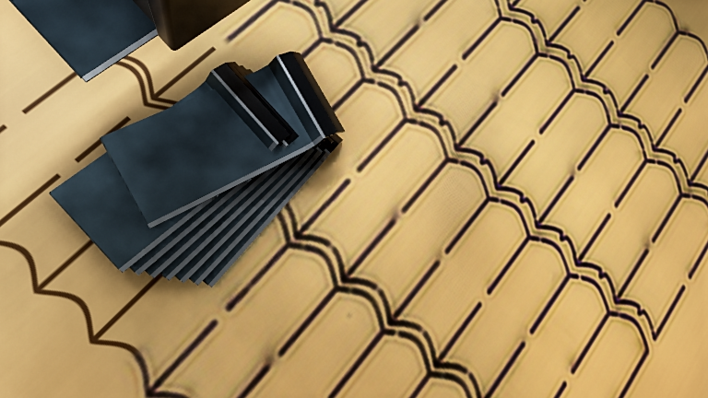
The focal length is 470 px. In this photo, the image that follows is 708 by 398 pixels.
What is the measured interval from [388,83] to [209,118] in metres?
0.054

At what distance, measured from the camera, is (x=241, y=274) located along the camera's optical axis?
120mm

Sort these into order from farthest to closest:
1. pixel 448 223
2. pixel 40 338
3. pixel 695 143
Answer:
pixel 695 143 > pixel 448 223 > pixel 40 338

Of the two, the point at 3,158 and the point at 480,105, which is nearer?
the point at 3,158

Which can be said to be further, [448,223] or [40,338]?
[448,223]

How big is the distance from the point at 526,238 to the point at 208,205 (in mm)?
92

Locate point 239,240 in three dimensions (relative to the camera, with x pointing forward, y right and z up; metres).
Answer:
(0.119, -0.029, -0.011)

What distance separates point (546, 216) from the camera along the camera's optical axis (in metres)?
0.145

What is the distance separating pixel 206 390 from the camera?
0.371ft

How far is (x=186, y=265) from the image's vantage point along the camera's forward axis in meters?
0.114

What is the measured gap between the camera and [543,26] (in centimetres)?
15.9

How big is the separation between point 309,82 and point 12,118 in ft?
0.236

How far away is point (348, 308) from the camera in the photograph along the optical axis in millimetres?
125

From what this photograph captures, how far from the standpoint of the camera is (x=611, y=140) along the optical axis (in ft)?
0.514

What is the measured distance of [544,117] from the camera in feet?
0.498

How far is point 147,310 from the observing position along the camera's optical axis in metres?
0.113

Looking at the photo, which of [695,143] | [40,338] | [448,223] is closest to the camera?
[40,338]

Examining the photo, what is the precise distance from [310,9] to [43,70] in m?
0.072

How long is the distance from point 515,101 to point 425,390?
9.1 centimetres

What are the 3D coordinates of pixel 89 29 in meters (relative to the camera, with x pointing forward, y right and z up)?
(0.090, -0.050, 0.032)

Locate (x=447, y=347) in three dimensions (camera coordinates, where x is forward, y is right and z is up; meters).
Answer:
(0.129, 0.026, -0.041)

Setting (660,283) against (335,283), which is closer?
(335,283)

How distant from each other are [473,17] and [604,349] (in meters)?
0.110
